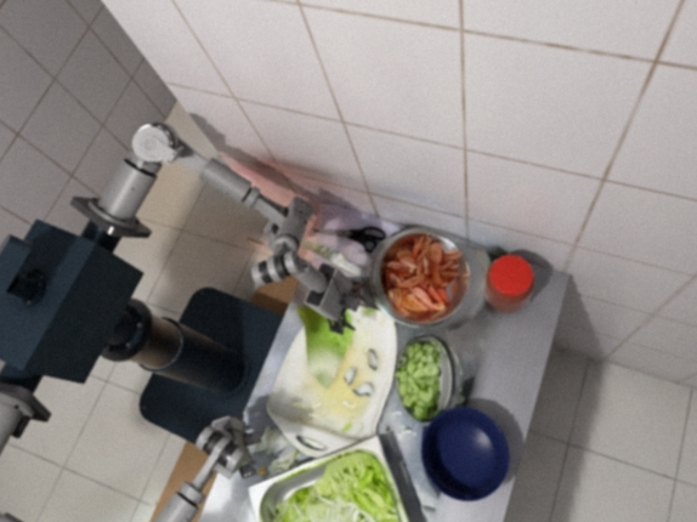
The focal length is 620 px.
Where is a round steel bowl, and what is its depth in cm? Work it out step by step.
Location: (373, 278)
Edge pixels: (366, 277), (469, 277)
Span in pixels = 469 − 366 = 103 px
Physical span ≈ 26.4 cm
Depth = focal length × physical span / span in pixels = 620 × 26.4 / 103 = 158.9 cm
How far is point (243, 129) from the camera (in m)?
1.482
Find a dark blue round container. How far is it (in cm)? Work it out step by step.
Location: (468, 471)
Edge pixels: (421, 454), (509, 454)
Span in pixels = 509 − 421 = 88 px
Physical span ≈ 19.3 cm
Depth = focal length × physical span / span in pixels = 620 × 19.3 / 88 = 136.0 cm
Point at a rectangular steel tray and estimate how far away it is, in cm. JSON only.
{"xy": [260, 493], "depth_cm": 140.2}
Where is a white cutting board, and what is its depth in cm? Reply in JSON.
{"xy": [299, 387], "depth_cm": 157.3}
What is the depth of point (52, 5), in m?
2.254
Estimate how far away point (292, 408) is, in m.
1.556
